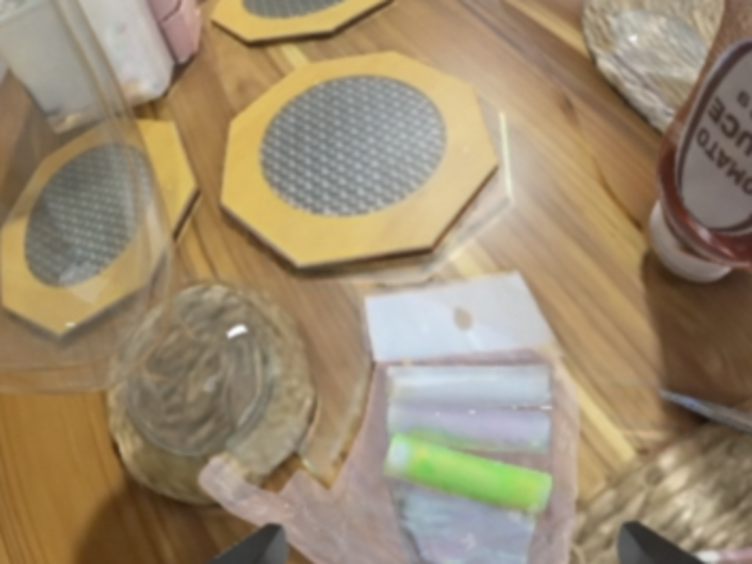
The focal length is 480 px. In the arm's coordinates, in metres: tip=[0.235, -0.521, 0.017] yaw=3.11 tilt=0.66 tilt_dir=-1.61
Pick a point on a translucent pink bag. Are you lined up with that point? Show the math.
Translucent pink bag: pixel (461, 482)
Where the gripper would land if lowered straight down: (451, 541)
Offset right in the picture ≈ 0.002 m
Offset up in the picture ≈ 0.020 m
Picture right, in the arm's axes = (cos(yaw), sin(yaw)) = (cos(3.11), sin(3.11)) = (-1.000, 0.032)
Picture up, in the arm's axes = (-sin(yaw), cos(yaw)) = (-0.032, -1.000)
Move = offset right * picture right + offset up * picture up = 0.002 * (-1.000, 0.032) + 0.020 * (-0.032, -1.000) = (-0.003, -0.020) m
New position = tip + move = (0.235, -0.521) + (-0.003, -0.020) = (0.232, -0.541) m
Distance to move = sqrt((-0.003)^2 + (-0.020)^2) = 0.02022 m
Lined up (within 0.02 m)? 0.02022 >= 0.02, so no
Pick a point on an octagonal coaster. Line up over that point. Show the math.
Octagonal coaster: pixel (303, 167)
Where the gripper would land if lowered straight down: (451, 541)
Offset right in the picture ≈ -0.070 m
Offset up in the picture ≈ 0.159 m
Picture right, in the arm's axes = (cos(yaw), sin(yaw)) = (cos(3.11), sin(3.11)) = (-1.000, 0.032)
Picture up, in the arm's axes = (-sin(yaw), cos(yaw)) = (-0.032, -1.000)
Move = offset right * picture right + offset up * picture up = -0.070 * (-1.000, 0.032) + 0.159 * (-0.032, -1.000) = (0.065, -0.161) m
New position = tip + move = (0.235, -0.521) + (0.065, -0.161) = (0.300, -0.682) m
Distance to move = sqrt(0.065^2 + (-0.161)^2) = 0.174 m
Lined up before the move (within 0.02 m)? 0.174 >= 0.02, so no
